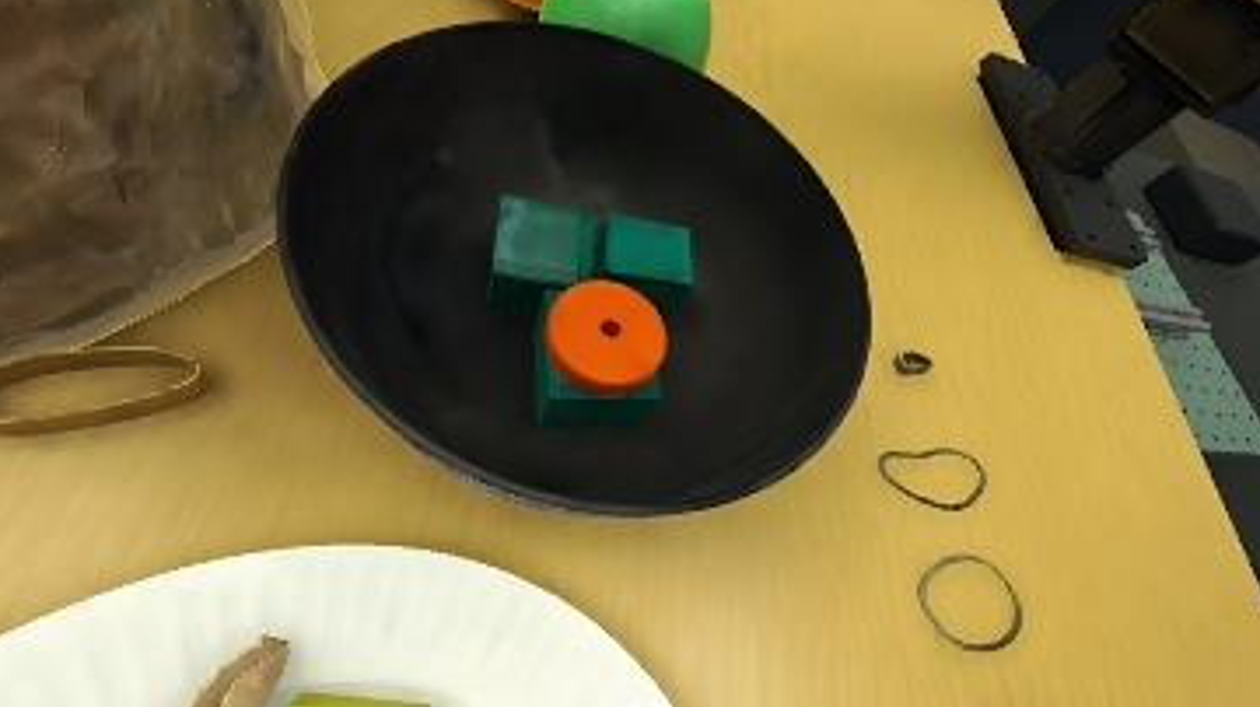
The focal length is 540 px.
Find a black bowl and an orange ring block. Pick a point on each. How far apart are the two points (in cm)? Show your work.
Black bowl: pixel (439, 180), depth ~ 19.7 cm
Orange ring block: pixel (600, 323), depth ~ 17.0 cm
Offset in the image plane ~ 8.2 cm
Depth offset = 19.7 - 17.0 = 2.7 cm
Straight-line distance = sqrt(offset in the image plane**2 + depth offset**2) = sqrt(8.2**2 + 2.7**2) = 8.6 cm
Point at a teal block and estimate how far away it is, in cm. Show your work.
Pixel: (537, 257)
Edges: (493, 251), (591, 267)
Size in pixels = sqrt((591 - 493)**2 + (267 - 251)**2) = 99 px
True size ~ 3.3 cm
Depth = focal length * true size / size in pixels = 540 * 3.3 / 99 = 18.0 cm
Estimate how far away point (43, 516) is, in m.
0.142
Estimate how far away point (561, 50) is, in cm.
19.2
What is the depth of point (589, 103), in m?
0.210
